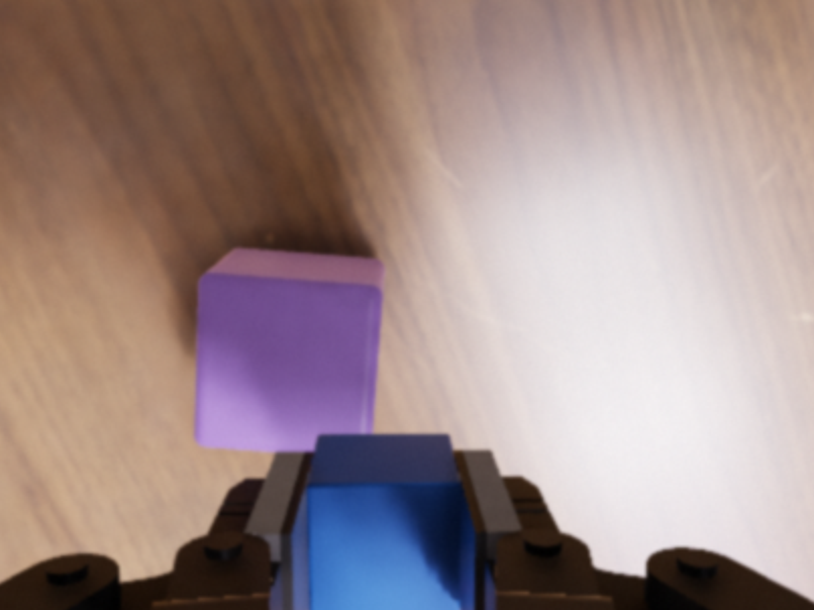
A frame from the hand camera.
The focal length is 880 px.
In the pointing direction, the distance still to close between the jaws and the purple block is 5.0 centimetres.
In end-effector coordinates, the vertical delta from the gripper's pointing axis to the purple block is 2.4 centimetres up.
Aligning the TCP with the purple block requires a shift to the left.
